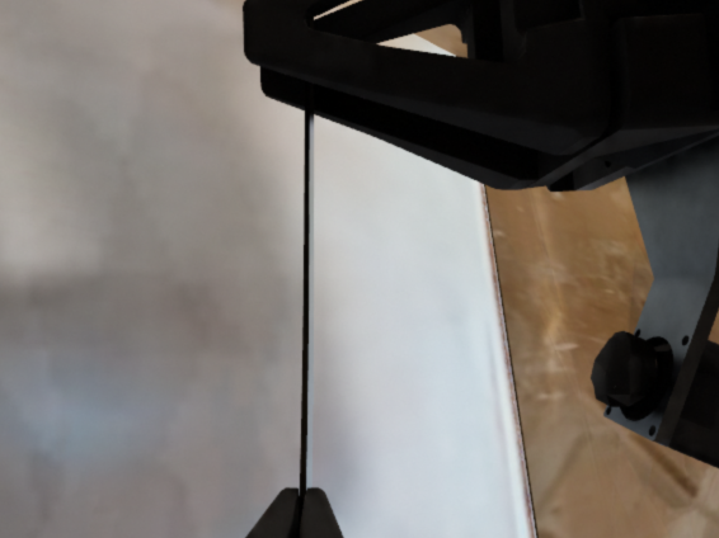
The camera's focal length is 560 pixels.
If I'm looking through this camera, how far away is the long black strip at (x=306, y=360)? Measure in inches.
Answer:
4.4 in, roughly.
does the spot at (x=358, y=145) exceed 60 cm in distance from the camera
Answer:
no
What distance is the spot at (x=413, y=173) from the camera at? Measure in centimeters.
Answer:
The spot at (x=413, y=173) sits about 35.6 cm away.
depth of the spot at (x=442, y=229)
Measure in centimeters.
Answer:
That's 35.6 cm.
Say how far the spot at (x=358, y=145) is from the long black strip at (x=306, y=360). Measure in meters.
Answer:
Straight line: 0.240 m.
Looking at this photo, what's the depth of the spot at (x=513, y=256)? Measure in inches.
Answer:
Maybe 17.1 in.
